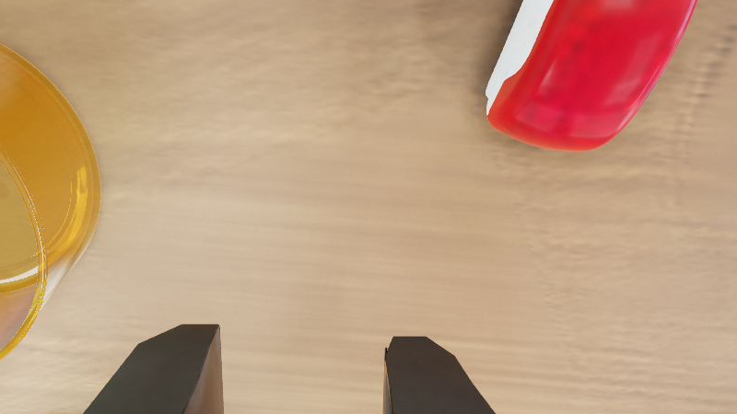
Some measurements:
The z-distance from the camera to pixel <426, 8> is 15 cm.
The estimated depth of pixel <684, 278> from the camera is 18 cm.
The depth of pixel <707, 61> is 15 cm.
The depth of pixel <721, 39> is 15 cm.
Of pixel <637, 376> and pixel <438, 77>, the camera is farther from pixel <637, 376>.
The distance between the lens and pixel <329, 385> is 20 cm.
The vector from pixel <707, 61> to pixel <438, 77> has a length of 7 cm.
Pixel <721, 39> and pixel <637, 376> sit about 10 cm from each other.
